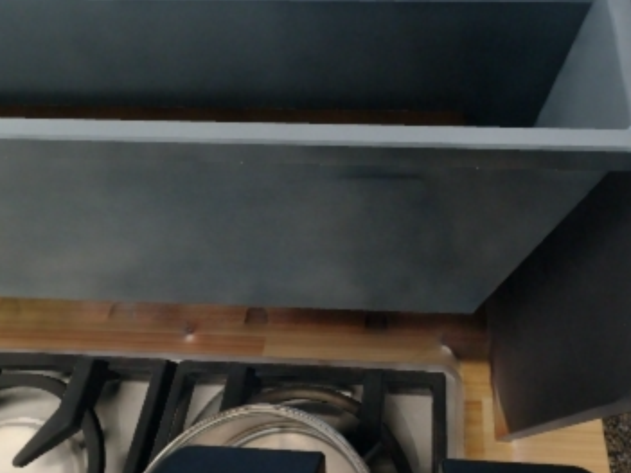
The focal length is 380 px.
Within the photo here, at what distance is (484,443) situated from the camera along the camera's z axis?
17.2 cm

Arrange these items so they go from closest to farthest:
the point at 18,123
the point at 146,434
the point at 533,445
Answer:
the point at 18,123 < the point at 533,445 < the point at 146,434

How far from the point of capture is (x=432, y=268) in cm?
11.8

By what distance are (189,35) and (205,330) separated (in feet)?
0.568

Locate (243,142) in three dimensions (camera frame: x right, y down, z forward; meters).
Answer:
(-0.011, -0.015, 0.071)

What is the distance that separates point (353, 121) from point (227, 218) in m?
0.042

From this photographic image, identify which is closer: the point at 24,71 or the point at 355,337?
the point at 24,71

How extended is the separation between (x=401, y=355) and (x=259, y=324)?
85mm

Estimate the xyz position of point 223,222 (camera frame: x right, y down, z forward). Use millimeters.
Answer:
(-21, -3, 107)

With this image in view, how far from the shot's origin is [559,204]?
0.076m

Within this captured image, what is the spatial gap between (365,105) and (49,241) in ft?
0.343

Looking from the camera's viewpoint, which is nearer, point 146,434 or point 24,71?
point 24,71

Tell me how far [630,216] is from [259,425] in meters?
0.156

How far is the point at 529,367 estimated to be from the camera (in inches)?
4.93

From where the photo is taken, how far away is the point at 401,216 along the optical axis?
0.299 feet

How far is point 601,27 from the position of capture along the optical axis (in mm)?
70

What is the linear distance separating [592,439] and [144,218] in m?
0.215

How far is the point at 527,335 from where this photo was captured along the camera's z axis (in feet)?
0.423

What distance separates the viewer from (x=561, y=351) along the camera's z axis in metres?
0.098

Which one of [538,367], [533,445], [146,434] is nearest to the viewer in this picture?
[538,367]

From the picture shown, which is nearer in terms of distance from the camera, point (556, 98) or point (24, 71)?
point (556, 98)

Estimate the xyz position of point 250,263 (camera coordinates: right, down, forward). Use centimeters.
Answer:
(-1.9, 1.0, 13.4)

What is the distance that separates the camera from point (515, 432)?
140 millimetres
